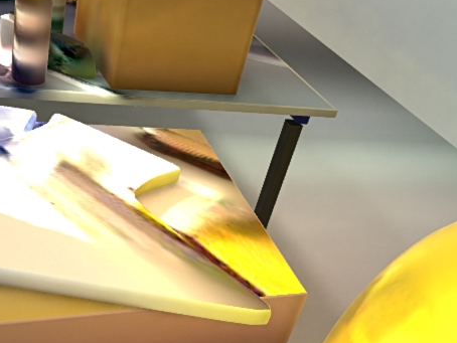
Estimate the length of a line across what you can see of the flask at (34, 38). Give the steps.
Actual size ~ 6.1 cm
Edge pixels: (13, 37), (49, 39)
Size in pixels = sqrt((49 - 13)**2 + (39 - 37)**2) = 36 px
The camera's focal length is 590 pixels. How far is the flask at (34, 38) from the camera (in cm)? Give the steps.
Distance from the camera = focal length * actual size / size in pixels = 590 * 6.1 / 36 = 100.0 cm
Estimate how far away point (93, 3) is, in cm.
122.7
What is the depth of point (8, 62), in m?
1.126
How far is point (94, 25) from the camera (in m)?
1.231
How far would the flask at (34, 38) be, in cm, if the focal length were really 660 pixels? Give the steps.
Distance from the camera = focal length * actual size / size in pixels = 660 * 6.1 / 36 = 111.8 cm
